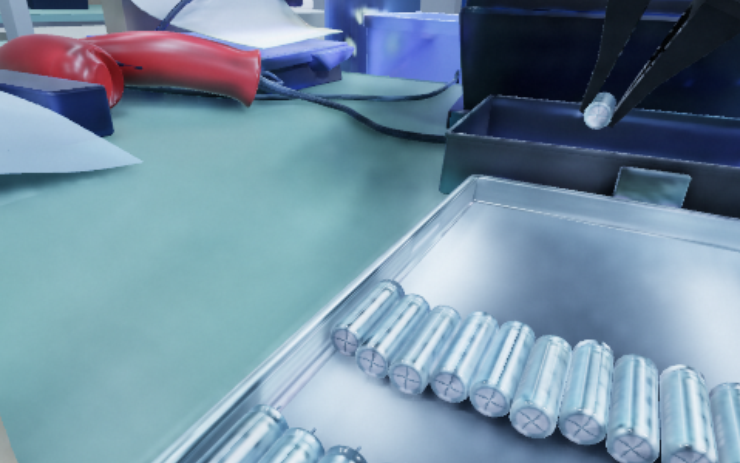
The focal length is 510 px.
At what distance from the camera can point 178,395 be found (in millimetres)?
166

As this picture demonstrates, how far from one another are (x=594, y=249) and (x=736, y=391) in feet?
0.448

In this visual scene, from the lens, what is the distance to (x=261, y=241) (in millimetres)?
280

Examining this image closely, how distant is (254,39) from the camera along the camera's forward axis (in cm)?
71.1

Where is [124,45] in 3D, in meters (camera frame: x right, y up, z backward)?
(-0.255, 0.187, -0.564)

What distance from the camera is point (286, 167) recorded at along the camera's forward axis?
40.8 centimetres

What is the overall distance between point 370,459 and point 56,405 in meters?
0.102

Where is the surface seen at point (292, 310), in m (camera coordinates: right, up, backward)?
(-0.033, -0.036, -0.217)

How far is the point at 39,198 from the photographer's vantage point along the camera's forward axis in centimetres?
32.7

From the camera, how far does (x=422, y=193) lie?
36.3 centimetres

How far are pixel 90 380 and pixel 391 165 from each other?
0.962 ft

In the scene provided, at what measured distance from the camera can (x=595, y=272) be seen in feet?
0.842

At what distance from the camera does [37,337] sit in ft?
0.635

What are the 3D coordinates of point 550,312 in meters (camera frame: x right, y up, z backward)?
(0.079, -0.037, -0.220)

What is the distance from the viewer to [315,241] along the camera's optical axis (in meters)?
0.283
